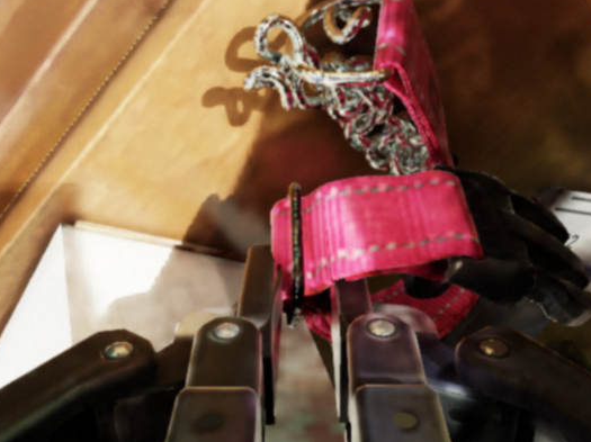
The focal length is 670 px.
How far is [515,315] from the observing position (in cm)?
29.7

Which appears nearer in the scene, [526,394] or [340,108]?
[526,394]

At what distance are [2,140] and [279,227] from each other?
0.268ft

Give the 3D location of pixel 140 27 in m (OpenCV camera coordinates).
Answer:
(-0.039, -0.048, 0.170)

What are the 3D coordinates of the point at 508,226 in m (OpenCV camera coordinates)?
(0.045, 0.001, 0.143)

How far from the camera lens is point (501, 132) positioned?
221 mm

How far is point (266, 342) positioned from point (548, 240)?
0.070m

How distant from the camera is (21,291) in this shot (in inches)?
7.93

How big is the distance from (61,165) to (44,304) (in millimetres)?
38

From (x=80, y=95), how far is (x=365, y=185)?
8.1 centimetres

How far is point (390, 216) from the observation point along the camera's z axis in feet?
0.468

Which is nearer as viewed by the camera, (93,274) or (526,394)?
(526,394)

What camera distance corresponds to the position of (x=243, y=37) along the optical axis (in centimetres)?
16.7

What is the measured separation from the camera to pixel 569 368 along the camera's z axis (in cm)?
10.7

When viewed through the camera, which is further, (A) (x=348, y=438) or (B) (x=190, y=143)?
(B) (x=190, y=143)

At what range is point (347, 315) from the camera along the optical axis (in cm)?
12.8

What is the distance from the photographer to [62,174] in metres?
0.179

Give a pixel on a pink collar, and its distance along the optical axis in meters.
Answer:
[438,262], 0.141 meters
